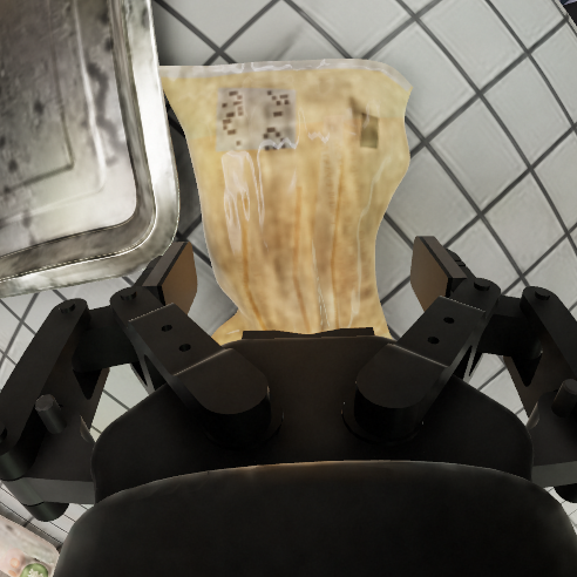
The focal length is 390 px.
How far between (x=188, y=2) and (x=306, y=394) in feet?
0.559

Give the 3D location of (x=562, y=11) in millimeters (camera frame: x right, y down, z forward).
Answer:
(141, -146, 129)

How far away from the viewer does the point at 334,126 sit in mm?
134

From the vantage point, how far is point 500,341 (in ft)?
0.332

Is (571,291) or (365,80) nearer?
(365,80)

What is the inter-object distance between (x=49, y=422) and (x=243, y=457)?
44mm

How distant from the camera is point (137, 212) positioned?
172mm

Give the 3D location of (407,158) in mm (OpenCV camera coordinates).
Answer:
(47, -52, 145)

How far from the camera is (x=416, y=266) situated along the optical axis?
14.1cm

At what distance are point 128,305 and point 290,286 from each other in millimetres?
73

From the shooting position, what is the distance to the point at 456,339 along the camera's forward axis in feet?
0.241

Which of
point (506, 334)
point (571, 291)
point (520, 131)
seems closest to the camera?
point (506, 334)

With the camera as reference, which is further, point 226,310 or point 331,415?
point 226,310

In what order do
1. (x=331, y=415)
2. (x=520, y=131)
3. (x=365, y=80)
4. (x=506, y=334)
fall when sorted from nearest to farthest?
1. (x=331, y=415)
2. (x=506, y=334)
3. (x=365, y=80)
4. (x=520, y=131)

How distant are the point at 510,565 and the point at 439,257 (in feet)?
0.364

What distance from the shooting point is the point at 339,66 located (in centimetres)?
13.5

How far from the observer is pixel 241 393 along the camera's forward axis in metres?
0.060

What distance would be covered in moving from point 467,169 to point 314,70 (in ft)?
0.286

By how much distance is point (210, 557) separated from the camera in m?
0.022

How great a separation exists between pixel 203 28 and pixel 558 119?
181 mm

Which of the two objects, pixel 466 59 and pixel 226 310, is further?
pixel 226 310

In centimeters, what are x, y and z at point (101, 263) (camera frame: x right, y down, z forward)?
(-8.9, -1.2, 16.9)

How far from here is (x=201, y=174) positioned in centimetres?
14.6
